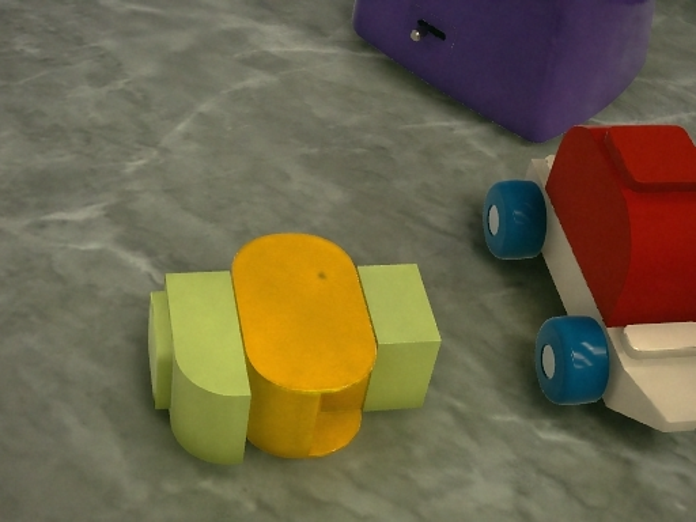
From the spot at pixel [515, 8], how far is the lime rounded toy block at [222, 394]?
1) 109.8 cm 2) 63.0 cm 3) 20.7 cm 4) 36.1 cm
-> 3
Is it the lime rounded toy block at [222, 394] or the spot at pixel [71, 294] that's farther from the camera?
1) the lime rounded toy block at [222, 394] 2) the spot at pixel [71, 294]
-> 2
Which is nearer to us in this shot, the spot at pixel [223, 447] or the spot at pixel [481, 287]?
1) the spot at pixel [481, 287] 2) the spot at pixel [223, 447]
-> 2
